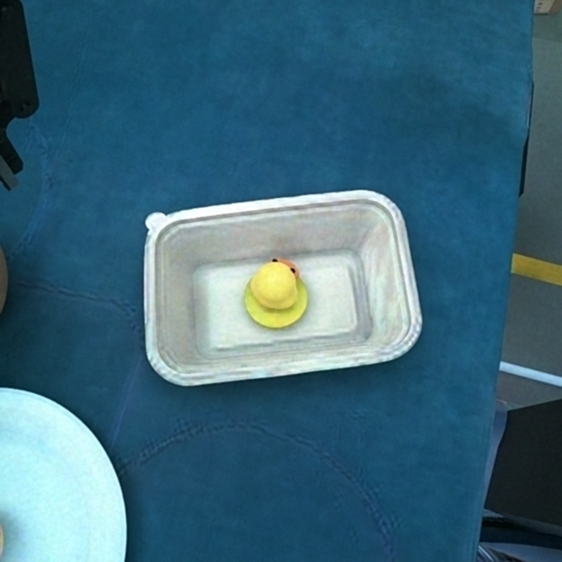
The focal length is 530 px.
Operator: Say the depth of the yellow chick toy at pixel x=277, y=281.
A) 0.101 m
B) 0.375 m
C) 0.194 m
D) 0.052 m
Robot: B)
Operator: Depth of the off-white rectangular open container at pixel x=383, y=322 from the viewer?
A) 0.276 m
B) 0.390 m
Robot: B)
Operator: How far into the scene is the point at x=27, y=67, counting from the camera?
A) 0.206 m
B) 0.867 m
C) 0.537 m
D) 0.333 m
Robot: A)
Operator: distance from camera to the point at x=211, y=249?
A) 0.698 m
B) 0.242 m
C) 0.411 m
Robot: C)
Operator: Between the point at x=57, y=452 and the point at x=520, y=470, which is further from where the shot was taken?
A) the point at x=520, y=470
B) the point at x=57, y=452
Robot: A)
Operator: which one closer to camera, the point at x=18, y=533 or the point at x=546, y=490?
A) the point at x=546, y=490
B) the point at x=18, y=533
Robot: B)
Operator: Checking: how far is the yellow chick toy at pixel x=277, y=281 from the off-white rectangular open container at pixel x=383, y=322?
A) 0.131 m
B) 0.084 m
C) 0.204 m
D) 0.317 m
Robot: B)
